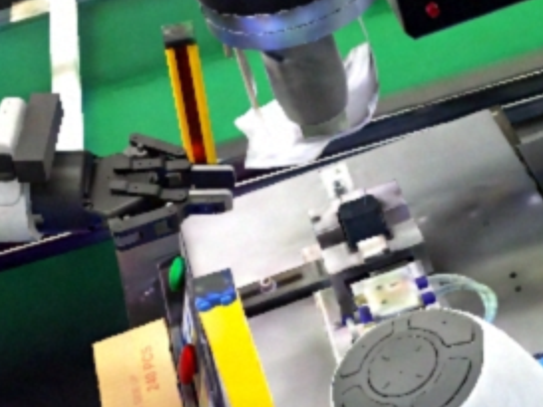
Question: Which of the point at 275,332 and the yellow light curtain near 229,334 is at the greater distance from the camera?
Answer: the point at 275,332

Question: Where along the depth axis is the brown cardboard near 118,370, counting from the camera?
Answer: 1.47 m

Question: The point at 34,102 is how far from the camera?
Answer: 1.26 m

